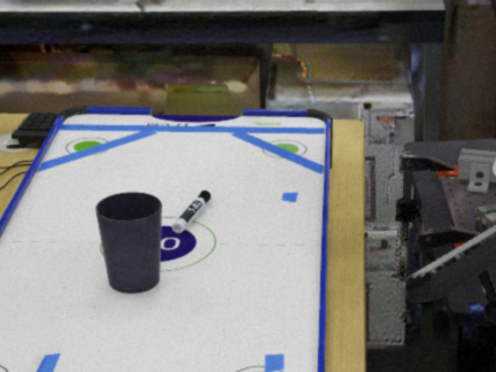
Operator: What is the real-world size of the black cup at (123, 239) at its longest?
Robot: Approximately 0.14 m.
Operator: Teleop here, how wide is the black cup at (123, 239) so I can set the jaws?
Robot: About 0.08 m.
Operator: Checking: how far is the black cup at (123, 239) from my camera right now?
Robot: That's 1.57 m.
